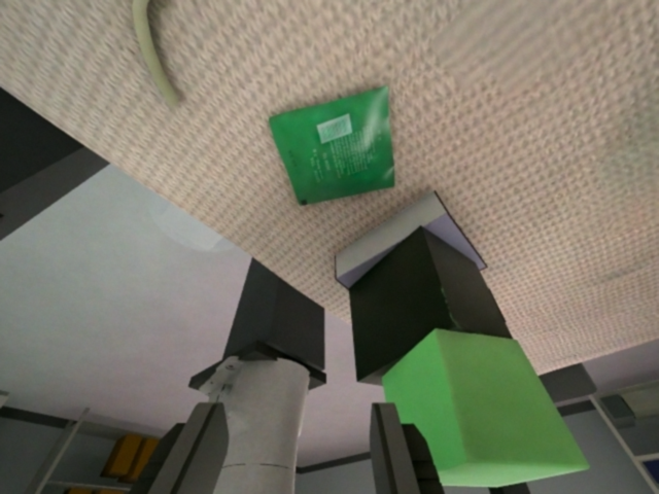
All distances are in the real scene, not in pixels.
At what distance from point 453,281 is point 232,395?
15.61 inches

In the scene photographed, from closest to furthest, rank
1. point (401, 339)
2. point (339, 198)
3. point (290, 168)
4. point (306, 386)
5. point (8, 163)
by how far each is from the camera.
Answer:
point (401, 339), point (290, 168), point (339, 198), point (8, 163), point (306, 386)

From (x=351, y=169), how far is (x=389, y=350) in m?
0.155

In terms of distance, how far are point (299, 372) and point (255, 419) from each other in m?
0.096

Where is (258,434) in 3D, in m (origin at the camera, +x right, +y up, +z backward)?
(-0.100, -0.267, -0.384)

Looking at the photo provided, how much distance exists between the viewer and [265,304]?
20.87 inches

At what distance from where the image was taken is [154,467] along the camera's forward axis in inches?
2.74

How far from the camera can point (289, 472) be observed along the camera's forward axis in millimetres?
378

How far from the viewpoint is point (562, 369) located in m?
1.050

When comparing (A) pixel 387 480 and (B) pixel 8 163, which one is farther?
(B) pixel 8 163

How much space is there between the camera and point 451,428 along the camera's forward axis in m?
0.139

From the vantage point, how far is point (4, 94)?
13.03 inches

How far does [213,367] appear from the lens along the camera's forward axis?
490mm

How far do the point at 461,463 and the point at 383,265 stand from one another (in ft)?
0.520

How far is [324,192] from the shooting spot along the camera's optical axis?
0.855ft

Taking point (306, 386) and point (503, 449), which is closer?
point (503, 449)

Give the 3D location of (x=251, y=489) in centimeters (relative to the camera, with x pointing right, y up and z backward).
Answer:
(-9.8, -30.6, -34.1)
